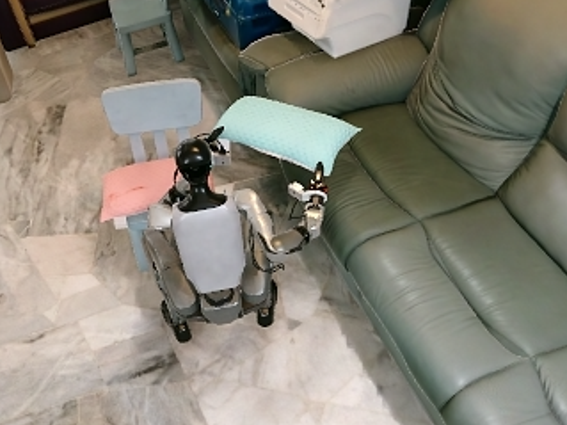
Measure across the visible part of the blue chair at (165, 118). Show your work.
Physical span ≈ 35.9 cm
Edges: (110, 127), (202, 113)
Apparent span = √((202 − 110)² + (127 − 113)²) = 93 px
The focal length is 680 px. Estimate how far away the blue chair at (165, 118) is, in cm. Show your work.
Distance = focal length × physical span ÷ apparent span = 680 × 35.9 ÷ 93 = 262.5 cm
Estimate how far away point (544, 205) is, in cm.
207.9
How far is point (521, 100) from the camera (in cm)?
212.0
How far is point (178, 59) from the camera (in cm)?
366.6
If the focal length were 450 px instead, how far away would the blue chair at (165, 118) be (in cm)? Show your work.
Distance = focal length × physical span ÷ apparent span = 450 × 35.9 ÷ 93 = 173.7 cm
